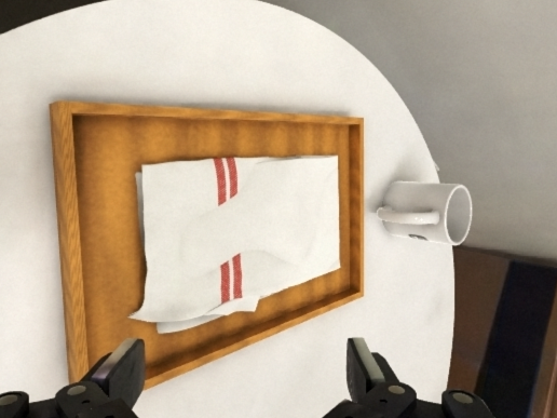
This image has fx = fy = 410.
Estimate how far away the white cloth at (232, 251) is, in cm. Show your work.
Physical span ≈ 14.7 cm
Endpoints: (230, 157), (234, 312)
Span in pixels = √((234 - 230)² + (312 - 157)²) = 155 px
Depth = focal length × physical span / span in pixels = 410 × 14.7 / 155 = 38.9 cm
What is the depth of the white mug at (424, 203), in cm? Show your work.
Physical span ≈ 7.9 cm
Endpoints: (423, 239), (425, 182)
Span in pixels = √((425 - 423)² + (239 - 182)²) = 57 px
Depth = focal length × physical span / span in pixels = 410 × 7.9 / 57 = 56.8 cm
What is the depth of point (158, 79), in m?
0.351
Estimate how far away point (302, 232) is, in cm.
44.9
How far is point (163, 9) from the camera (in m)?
0.351
